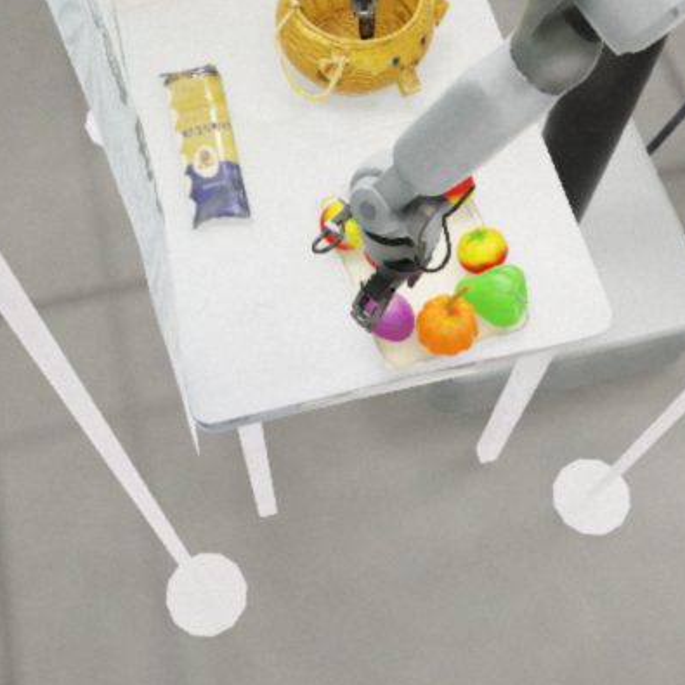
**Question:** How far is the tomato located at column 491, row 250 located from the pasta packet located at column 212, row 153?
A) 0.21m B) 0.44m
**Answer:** B) 0.44m

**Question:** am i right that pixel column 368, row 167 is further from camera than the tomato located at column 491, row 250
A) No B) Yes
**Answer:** A) No

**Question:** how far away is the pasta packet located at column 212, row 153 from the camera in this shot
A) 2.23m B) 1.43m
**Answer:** B) 1.43m

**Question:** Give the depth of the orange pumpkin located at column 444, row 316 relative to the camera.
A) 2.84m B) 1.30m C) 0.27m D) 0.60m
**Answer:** B) 1.30m

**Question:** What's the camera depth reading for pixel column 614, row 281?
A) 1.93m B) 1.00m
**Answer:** A) 1.93m

